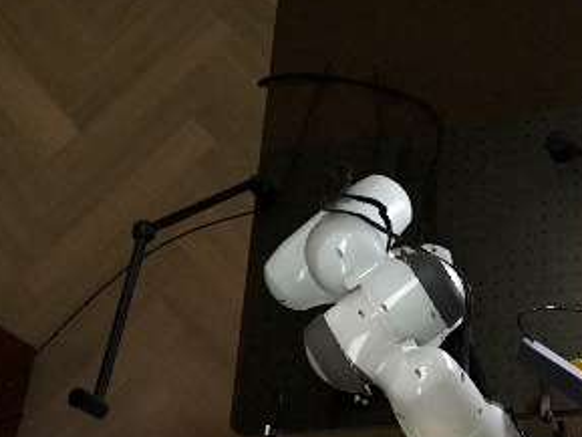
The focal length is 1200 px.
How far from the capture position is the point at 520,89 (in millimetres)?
2316

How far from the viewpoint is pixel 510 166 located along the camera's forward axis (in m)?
2.233

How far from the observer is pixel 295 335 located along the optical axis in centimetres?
226.1

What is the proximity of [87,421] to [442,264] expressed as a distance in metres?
2.066

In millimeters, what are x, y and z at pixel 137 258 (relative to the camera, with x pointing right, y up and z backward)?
(-255, -69, -2066)

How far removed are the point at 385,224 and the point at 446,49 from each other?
77.2 cm

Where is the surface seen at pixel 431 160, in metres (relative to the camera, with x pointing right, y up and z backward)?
(0.269, 0.112, -2.285)

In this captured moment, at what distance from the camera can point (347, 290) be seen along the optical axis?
1.566 meters

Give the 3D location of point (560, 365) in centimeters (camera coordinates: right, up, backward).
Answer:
(36.5, -19.9, -159.6)

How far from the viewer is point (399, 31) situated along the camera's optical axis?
2.509 metres

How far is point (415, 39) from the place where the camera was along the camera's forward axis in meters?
2.481

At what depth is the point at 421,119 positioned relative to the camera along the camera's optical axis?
7.814 ft

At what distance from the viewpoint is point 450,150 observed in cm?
230.6

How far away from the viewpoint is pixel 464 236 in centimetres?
220.5
